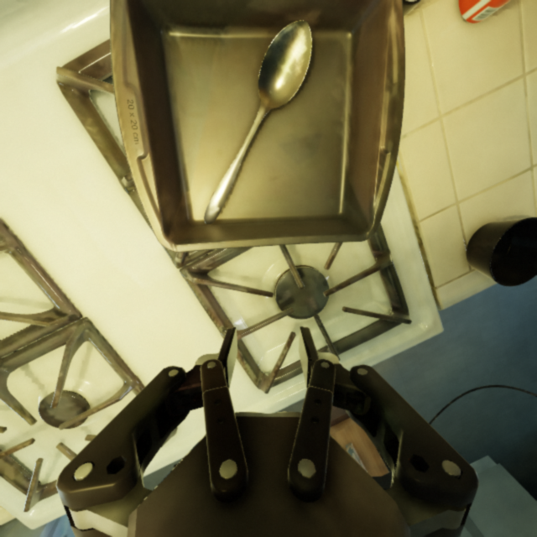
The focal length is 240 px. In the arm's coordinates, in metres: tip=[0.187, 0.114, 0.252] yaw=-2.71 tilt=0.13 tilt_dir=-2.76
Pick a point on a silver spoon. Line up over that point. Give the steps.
Silver spoon: pixel (278, 71)
Going straight down, the gripper lands at: (252, 267)
Gap right in the image ≈ 0.024 m
Gap up in the image ≈ 0.213 m
Image right, in the arm's axes = (cos(yaw), sin(yaw)) = (cos(-2.71), sin(-2.71)) = (-0.908, -0.418)
Image up, in the arm's axes = (-sin(yaw), cos(yaw)) = (0.418, -0.908)
Move = gap right × image right + gap up × image up = 0.024 × (-0.908, -0.418) + 0.213 × (0.418, -0.908) = (0.067, -0.203) m
Goal = tip + move = (0.187, 0.114) + (0.067, -0.203) = (0.254, -0.089) m
Distance to move = √(0.067² + (-0.203)²) = 0.214 m
Lined up already (within 0.02 m)? 0.214 ≥ 0.02, so no
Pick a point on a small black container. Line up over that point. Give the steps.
Small black container: pixel (513, 258)
Going straight down, the gripper lands at: (252, 267)
Gap right in the image ≈ 0.378 m
Gap up in the image ≈ 0.014 m
Image right, in the arm's axes = (cos(yaw), sin(yaw)) = (cos(-2.71), sin(-2.71)) = (-0.908, -0.418)
Image up, in the arm's axes = (-sin(yaw), cos(yaw)) = (0.418, -0.908)
Move = gap right × image right + gap up × image up = 0.378 × (-0.908, -0.418) + 0.014 × (0.418, -0.908) = (-0.337, -0.171) m
Goal = tip + move = (0.187, 0.114) + (-0.337, -0.171) = (-0.150, -0.057) m
Distance to move = √((-0.337)² + (-0.171)²) = 0.378 m
Lined up already (within 0.02 m)? 0.378 ≥ 0.02, so no
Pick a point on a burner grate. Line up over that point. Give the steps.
Burner grate: pixel (16, 360)
Going straight down, the gripper lands at: (252, 267)
Gap right in the image ≈ -0.312 m
Gap up in the image ≈ -0.103 m
Image right, in the arm's axes = (cos(yaw), sin(yaw)) = (cos(-2.71), sin(-2.71)) = (-0.908, -0.418)
Image up, in the arm's axes = (-sin(yaw), cos(yaw)) = (0.418, -0.908)
Move = gap right × image right + gap up × image up = -0.312 × (-0.908, -0.418) + (-0.103) × (0.418, -0.908) = (0.240, 0.224) m
Goal = tip + move = (0.187, 0.114) + (0.240, 0.224) = (0.427, 0.338) m
Distance to move = √(0.240² + 0.224²) = 0.328 m
Lined up already (within 0.02 m)? 0.328 ≥ 0.02, so no
